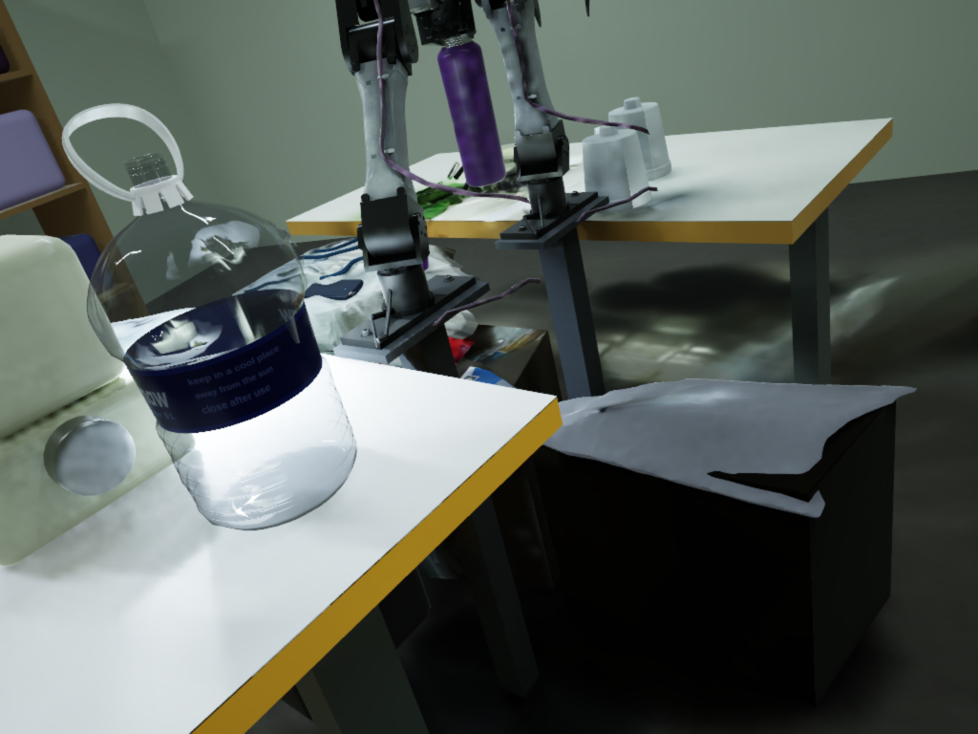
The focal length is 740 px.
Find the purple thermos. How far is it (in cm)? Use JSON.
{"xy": [454, 53], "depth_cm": 142.6}
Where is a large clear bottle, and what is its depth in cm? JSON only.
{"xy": [225, 276], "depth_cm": 56.4}
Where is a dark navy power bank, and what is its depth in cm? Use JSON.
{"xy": [330, 290], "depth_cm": 159.8}
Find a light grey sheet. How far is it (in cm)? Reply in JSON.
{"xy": [636, 419], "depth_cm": 119.9}
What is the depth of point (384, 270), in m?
0.984
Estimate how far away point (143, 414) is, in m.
0.781
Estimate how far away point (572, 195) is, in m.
1.332
